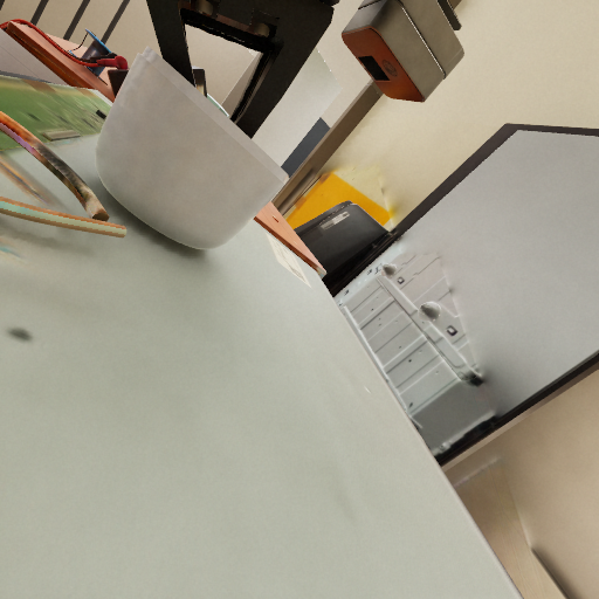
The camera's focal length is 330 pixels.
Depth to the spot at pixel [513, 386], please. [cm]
38.5cm.

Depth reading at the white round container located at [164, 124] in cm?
12.1cm.

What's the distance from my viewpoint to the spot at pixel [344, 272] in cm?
75.8cm.

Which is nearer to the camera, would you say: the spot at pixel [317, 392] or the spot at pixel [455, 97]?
The spot at pixel [317, 392].

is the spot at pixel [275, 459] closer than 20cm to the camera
Yes.

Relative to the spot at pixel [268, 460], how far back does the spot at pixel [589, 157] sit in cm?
40.0cm.

